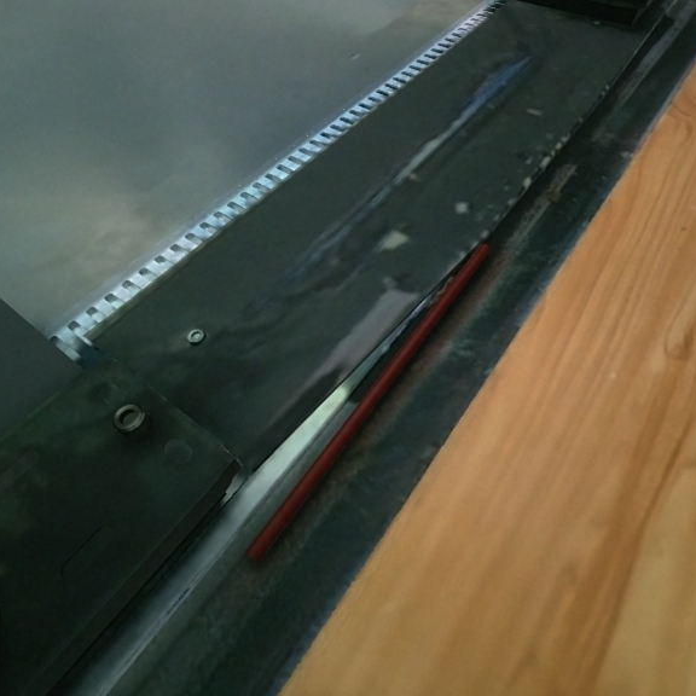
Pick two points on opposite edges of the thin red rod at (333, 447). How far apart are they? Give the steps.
Actual span ≈ 16.7 cm
Endpoints: (251, 558), (486, 244)
Span in the image = √((486 - 251)² + (558 - 244)²) = 392 px
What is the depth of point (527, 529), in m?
0.15
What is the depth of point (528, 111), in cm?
28.1
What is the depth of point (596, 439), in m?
0.16
